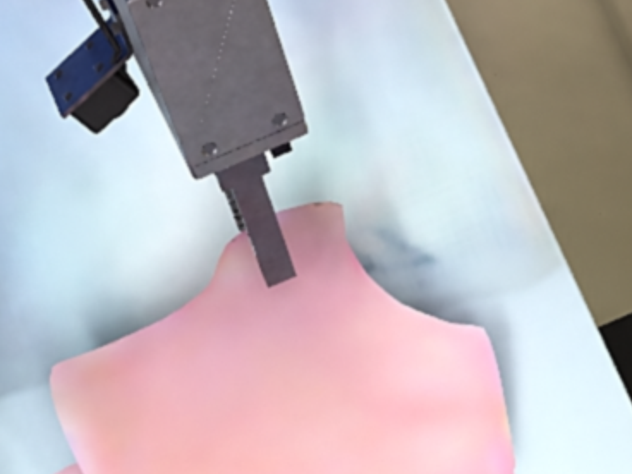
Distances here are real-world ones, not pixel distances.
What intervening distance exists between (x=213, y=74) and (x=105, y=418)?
0.21m

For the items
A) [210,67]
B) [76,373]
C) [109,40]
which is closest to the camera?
[210,67]

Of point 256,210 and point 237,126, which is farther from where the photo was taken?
point 256,210

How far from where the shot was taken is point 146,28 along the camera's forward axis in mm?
639

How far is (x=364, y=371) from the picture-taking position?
837 millimetres

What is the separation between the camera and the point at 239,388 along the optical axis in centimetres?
83.2

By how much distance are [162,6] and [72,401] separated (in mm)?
237

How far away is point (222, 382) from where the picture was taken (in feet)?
2.72

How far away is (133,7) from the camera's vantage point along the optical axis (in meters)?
0.63

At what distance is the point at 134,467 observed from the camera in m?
0.83

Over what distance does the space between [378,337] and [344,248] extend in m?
0.04

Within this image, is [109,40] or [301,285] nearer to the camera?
[109,40]

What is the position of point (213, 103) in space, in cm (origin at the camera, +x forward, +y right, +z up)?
(66.5, -3.4, 4.4)

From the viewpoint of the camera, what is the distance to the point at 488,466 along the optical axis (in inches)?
33.49

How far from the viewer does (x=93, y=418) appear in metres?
0.82

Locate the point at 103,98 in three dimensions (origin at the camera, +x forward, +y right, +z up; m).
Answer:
(0.732, -0.077, 0.050)

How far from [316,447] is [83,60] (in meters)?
0.20

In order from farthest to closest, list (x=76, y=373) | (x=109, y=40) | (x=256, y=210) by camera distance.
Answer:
(x=76, y=373)
(x=256, y=210)
(x=109, y=40)

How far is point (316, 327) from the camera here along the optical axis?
831 mm

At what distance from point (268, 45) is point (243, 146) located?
0.129 feet

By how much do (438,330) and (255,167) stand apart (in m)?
0.13

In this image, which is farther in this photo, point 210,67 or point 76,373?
point 76,373

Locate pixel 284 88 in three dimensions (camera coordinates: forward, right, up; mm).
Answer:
(670, -11, 49)
